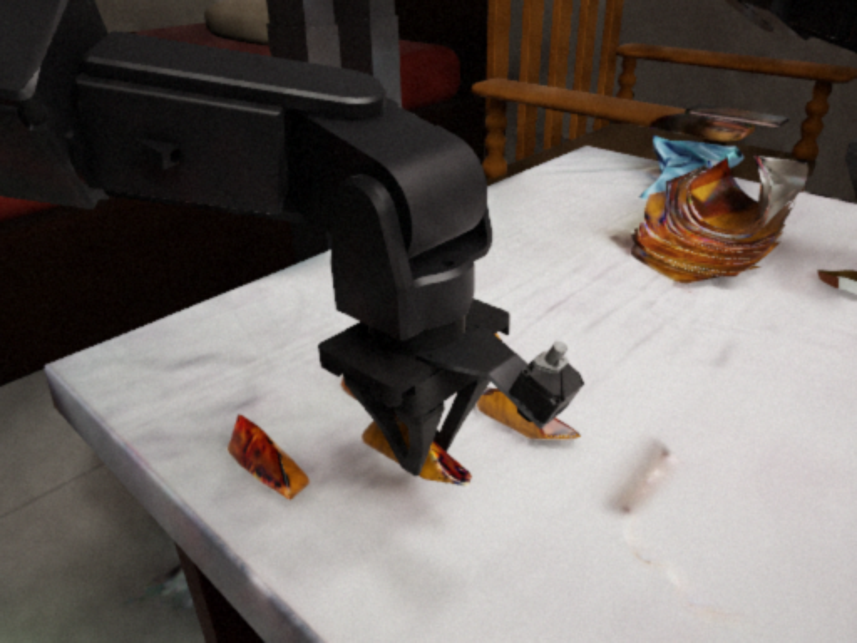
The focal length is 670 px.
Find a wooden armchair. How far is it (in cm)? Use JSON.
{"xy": [631, 128], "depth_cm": 182.0}
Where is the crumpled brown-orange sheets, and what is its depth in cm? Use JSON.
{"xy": [705, 191], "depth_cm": 80.0}
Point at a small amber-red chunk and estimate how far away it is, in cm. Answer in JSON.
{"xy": [444, 468], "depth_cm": 42.5}
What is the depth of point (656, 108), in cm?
120.8
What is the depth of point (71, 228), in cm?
146.6
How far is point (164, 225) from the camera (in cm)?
162.1
